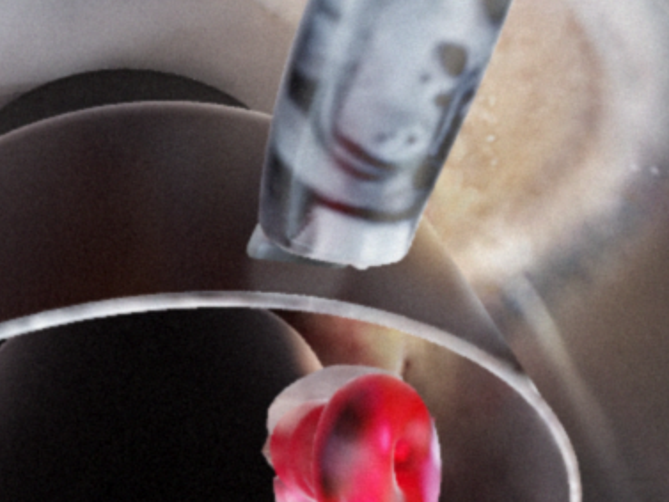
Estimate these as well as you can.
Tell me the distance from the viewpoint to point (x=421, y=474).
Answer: Maybe 4.3 inches.
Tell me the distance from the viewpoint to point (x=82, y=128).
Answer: Maybe 8.2 inches.
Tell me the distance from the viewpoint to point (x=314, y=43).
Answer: Maybe 5.2 inches.
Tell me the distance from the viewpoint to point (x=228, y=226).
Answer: Maybe 6.8 inches.
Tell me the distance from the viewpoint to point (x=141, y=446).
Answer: Maybe 7.6 inches.
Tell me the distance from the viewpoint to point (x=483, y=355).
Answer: Maybe 6.9 inches.
